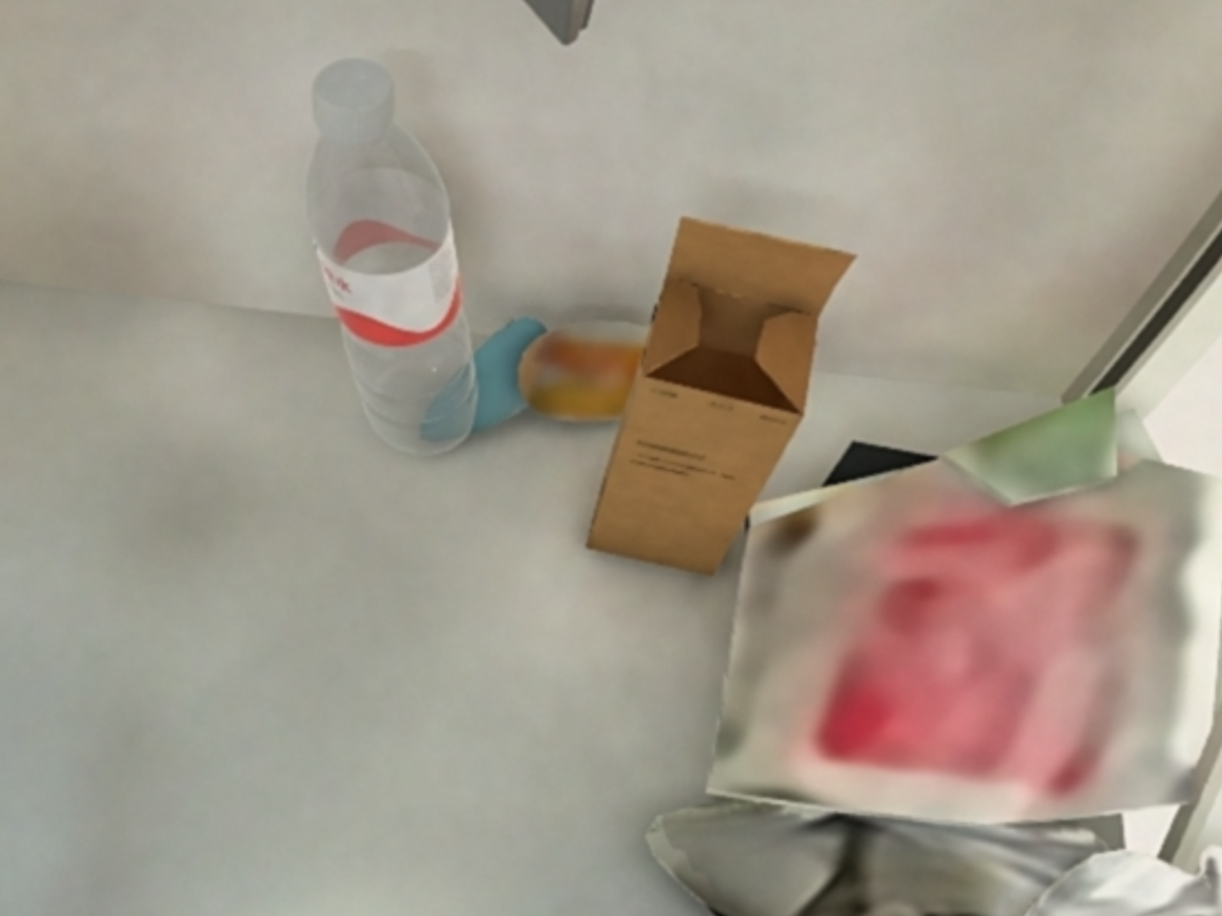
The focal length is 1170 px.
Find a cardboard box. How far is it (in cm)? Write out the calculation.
Location: (760, 291)
Opposite edges: (634, 375), (797, 424)
Size in the image = sqrt((797 - 634)^2 + (424 - 375)^2) = 170 px
Physical size: about 6.6 cm
Depth = focal length * physical size / size in the image = 1170 * 6.6 / 170 = 45.4 cm
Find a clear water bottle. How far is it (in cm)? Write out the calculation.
Location: (380, 309)
Opposite edges: (330, 301), (459, 278)
Size in the image = sqrt((459 - 330)^2 + (301 - 278)^2) = 131 px
Physical size: about 5.6 cm
Depth = focal length * physical size / size in the image = 1170 * 5.6 / 131 = 50.0 cm
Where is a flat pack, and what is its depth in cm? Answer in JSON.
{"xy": [850, 707], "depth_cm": 47.0}
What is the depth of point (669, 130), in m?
0.500
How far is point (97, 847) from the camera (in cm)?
45.4
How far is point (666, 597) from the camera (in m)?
0.554
